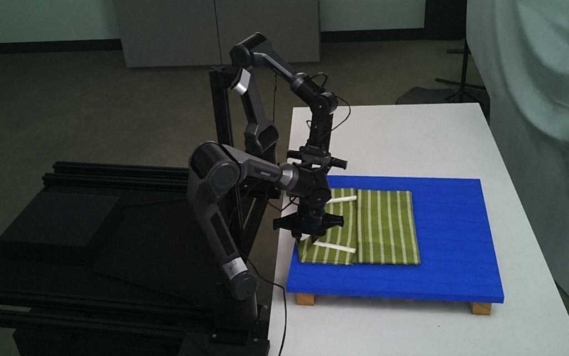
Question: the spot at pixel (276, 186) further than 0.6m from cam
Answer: Yep.

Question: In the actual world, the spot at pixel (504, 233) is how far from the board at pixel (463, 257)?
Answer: Roughly 0.25m.

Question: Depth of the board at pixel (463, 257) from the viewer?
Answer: Roughly 1.55m.

